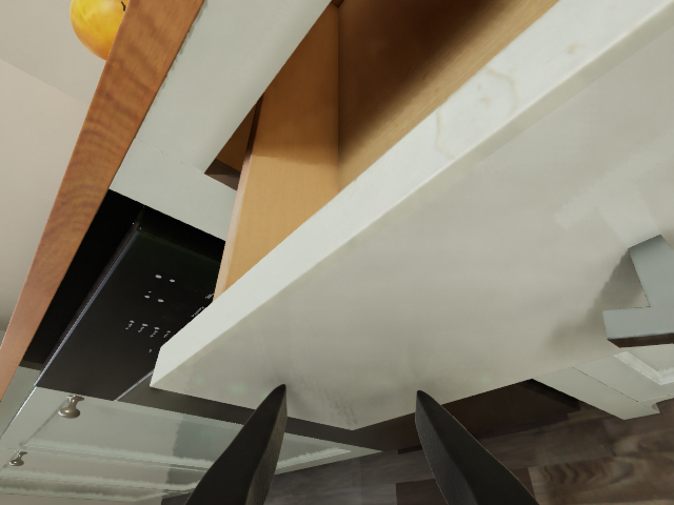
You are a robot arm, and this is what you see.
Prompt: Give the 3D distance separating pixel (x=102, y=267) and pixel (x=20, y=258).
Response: 151.1cm

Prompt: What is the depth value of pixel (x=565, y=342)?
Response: 14.1cm

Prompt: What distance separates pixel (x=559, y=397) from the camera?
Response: 64.4cm

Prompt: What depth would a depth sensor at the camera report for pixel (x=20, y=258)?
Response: 154.4cm

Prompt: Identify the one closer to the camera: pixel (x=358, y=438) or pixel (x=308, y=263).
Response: Pixel (x=308, y=263)

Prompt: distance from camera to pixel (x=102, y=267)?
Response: 40.7cm

